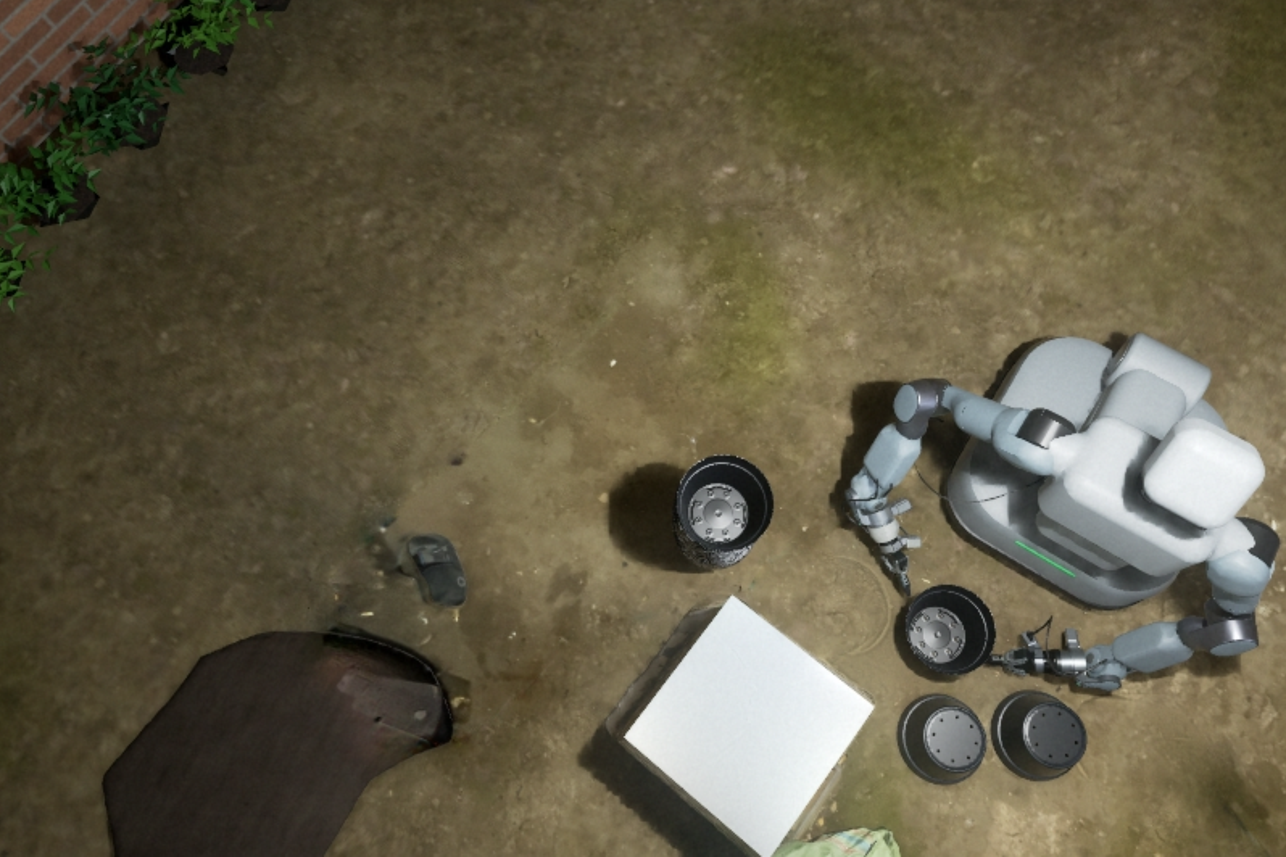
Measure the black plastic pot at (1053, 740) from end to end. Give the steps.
Real size ~ 23.4 cm
Endpoints: (1001, 700), (1070, 769)
Apparent size = sqrt((1070 - 1001)**2 + (769 - 700)**2) = 98 px
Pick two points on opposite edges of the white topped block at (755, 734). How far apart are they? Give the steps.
Real size ~ 55.8 cm
Endpoints: (654, 657), (829, 790)
Apparent size = sqrt((829 - 654)**2 + (790 - 657)**2) = 220 px
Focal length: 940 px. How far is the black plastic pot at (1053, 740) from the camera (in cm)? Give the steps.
Depth = focal length * real size / apparent size = 940 * 23.4 / 98 = 224.4 cm
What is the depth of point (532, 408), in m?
2.780
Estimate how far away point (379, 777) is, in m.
2.446
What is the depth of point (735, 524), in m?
2.272
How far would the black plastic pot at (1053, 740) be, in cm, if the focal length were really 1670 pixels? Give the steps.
Depth = focal length * real size / apparent size = 1670 * 23.4 / 98 = 398.8 cm
